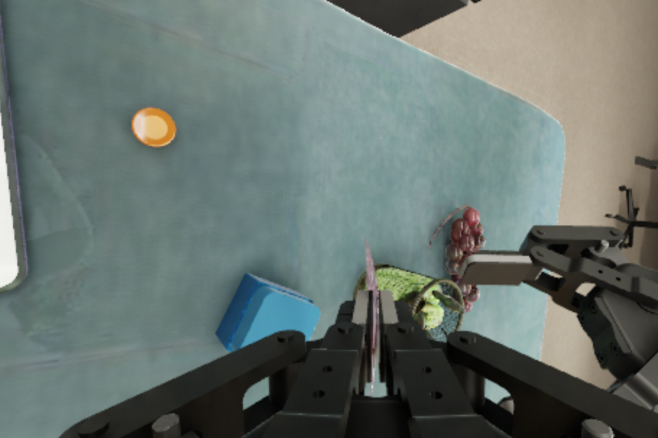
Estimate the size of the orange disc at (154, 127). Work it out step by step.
Real span ~ 2.9 cm
Opposite edges: (154, 108), (154, 145)
Span in the image = 145 - 108 = 37 px
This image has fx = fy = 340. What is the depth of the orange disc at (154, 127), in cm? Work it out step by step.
Distance = focal length * real span / span in the image = 340 * 2.9 / 37 = 26.6 cm
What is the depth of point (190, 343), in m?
0.305
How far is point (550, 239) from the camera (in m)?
0.213
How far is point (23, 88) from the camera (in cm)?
22.7
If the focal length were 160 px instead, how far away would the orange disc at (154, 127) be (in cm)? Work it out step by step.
Distance = focal length * real span / span in the image = 160 * 2.9 / 37 = 12.5 cm
